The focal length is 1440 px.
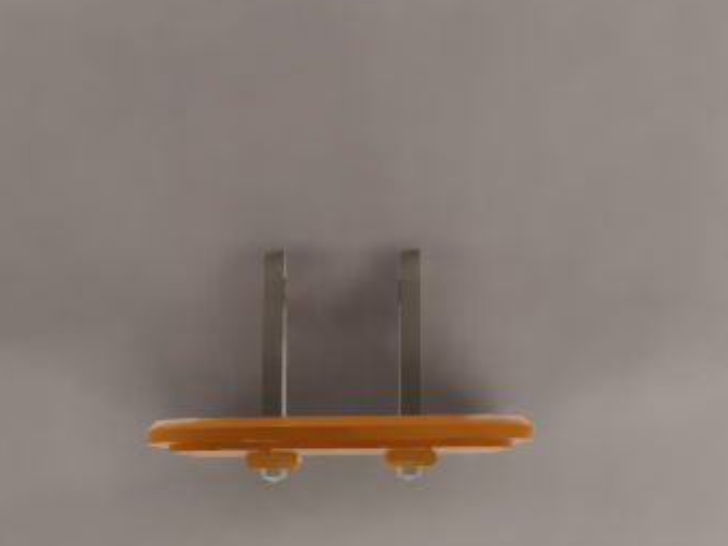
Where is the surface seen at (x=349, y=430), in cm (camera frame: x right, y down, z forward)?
(-0.1, 1.3, 11.5)

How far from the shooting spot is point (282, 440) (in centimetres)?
11.7

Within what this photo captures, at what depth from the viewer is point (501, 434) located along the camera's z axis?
11.6cm

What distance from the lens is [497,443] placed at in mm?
118

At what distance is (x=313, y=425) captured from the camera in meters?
0.115

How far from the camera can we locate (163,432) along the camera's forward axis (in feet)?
0.383

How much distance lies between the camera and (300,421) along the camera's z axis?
116mm

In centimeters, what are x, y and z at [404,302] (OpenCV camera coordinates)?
(0.4, 0.3, 12.9)

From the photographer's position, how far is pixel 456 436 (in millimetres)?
115

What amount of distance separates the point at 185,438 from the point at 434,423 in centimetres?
2.0

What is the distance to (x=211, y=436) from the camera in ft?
0.378

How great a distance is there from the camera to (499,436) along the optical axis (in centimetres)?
11.6

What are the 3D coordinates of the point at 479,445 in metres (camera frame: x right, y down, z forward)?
(0.009, 0.014, 0.117)

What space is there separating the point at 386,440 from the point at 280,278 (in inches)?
0.80
